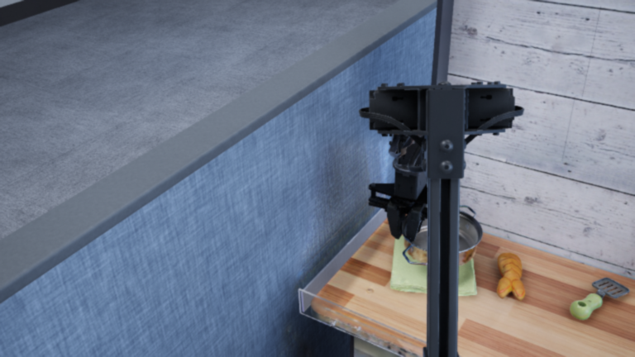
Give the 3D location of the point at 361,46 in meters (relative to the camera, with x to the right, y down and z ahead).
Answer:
(0.061, -0.182, 0.857)

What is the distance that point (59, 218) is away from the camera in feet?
1.758

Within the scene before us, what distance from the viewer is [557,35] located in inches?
27.42

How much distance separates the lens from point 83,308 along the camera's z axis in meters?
0.543

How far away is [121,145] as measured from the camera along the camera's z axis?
232.5cm

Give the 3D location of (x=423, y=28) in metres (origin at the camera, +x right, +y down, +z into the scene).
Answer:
(0.174, -0.246, 1.016)

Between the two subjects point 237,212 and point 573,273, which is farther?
point 573,273

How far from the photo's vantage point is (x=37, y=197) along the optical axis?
2.044m

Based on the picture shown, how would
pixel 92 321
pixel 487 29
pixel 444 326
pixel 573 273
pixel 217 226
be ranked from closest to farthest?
pixel 444 326 < pixel 92 321 < pixel 217 226 < pixel 487 29 < pixel 573 273

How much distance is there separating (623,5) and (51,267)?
60.7 centimetres

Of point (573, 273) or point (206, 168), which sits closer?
point (206, 168)

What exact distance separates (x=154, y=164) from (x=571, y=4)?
47.4 centimetres

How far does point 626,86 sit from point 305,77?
367 mm

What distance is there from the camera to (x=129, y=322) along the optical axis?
59.8 cm

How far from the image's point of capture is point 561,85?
2.365 feet

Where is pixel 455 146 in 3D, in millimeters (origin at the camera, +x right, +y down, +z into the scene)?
(92, -21, 414)

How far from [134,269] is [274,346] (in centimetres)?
33.9

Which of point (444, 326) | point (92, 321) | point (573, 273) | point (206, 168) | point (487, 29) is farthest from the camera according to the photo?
point (573, 273)

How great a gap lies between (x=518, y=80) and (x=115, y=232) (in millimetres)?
494

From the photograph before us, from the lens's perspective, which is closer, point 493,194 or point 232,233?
point 232,233

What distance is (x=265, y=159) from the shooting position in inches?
28.51

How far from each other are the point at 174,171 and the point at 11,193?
1.717 m

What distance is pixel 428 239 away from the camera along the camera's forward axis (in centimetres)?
43.9
